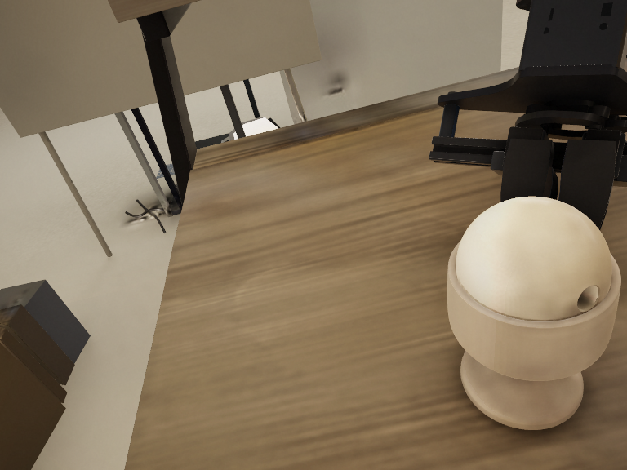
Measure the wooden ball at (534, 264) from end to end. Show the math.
Actual size ~ 3.5 cm
Edge pixels: (534, 196), (534, 321)
Size in the image = 321 - 196 = 125 px
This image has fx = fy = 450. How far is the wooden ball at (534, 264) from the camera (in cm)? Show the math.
Distance from the camera = focal length * actual size / size in the image = 450 * 3.5 / 125 = 12.6 cm
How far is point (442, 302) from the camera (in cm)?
20.7
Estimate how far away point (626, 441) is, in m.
0.15
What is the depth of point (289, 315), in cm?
22.1
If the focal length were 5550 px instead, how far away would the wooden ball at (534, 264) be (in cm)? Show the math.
Distance from the camera = focal length * actual size / size in the image = 5550 * 3.5 / 125 = 155.4 cm
